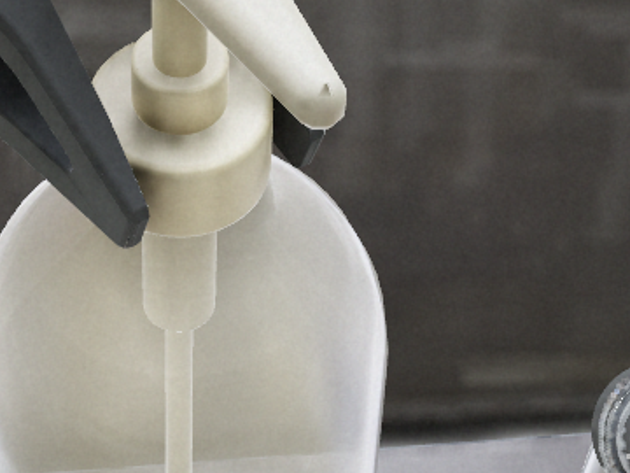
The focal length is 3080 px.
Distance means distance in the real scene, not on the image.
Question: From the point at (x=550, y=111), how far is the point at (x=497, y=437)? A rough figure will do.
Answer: 7 inches

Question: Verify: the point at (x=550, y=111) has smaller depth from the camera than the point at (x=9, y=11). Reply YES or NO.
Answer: NO

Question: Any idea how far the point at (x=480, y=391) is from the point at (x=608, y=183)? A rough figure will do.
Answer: 5 inches

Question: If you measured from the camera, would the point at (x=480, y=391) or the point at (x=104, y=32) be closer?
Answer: the point at (x=104, y=32)

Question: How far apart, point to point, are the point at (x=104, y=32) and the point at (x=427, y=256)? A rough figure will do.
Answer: 7 inches

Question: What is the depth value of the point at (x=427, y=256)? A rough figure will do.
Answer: 47 inches

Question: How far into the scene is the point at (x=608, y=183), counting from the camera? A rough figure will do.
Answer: 46 inches

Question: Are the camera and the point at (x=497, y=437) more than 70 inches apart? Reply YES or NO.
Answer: NO

